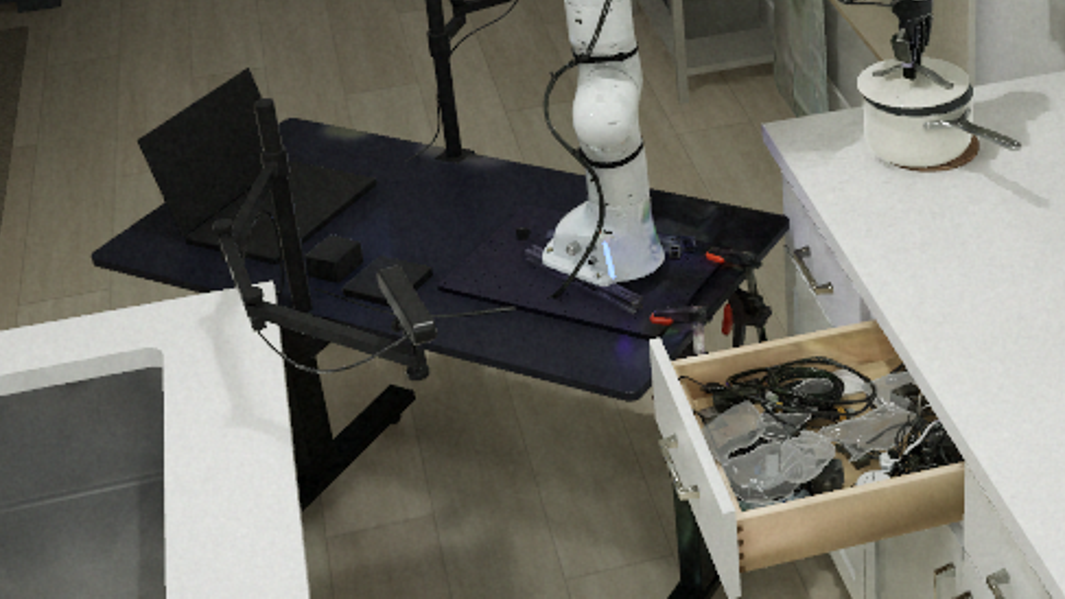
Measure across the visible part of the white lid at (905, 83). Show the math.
Real size ≈ 19.9 cm
Edge pixels: (857, 87), (968, 79)
Size in pixels = sqrt((968 - 857)^2 + (87 - 79)^2) = 111 px
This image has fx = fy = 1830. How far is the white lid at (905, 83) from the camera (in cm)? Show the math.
Depth = focal length * real size / size in pixels = 1830 * 19.9 / 111 = 328.1 cm
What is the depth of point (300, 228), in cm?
350.9
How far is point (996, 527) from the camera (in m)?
2.601
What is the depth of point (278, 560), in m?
2.439
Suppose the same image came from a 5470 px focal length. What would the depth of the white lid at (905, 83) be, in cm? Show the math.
Depth = focal length * real size / size in pixels = 5470 * 19.9 / 111 = 980.7 cm
